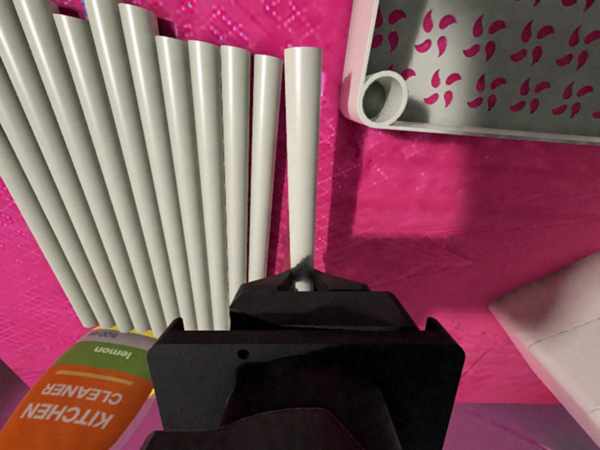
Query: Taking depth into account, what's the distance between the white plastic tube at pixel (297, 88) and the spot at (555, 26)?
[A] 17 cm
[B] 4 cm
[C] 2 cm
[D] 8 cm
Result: A
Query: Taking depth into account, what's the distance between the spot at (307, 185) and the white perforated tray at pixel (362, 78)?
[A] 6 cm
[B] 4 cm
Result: A
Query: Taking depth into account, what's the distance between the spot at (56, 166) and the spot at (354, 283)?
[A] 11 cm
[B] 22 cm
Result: B
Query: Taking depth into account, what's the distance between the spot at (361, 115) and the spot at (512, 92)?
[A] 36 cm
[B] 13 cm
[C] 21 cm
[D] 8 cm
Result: B
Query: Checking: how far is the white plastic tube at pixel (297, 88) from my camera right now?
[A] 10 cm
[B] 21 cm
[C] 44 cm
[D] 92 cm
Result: A
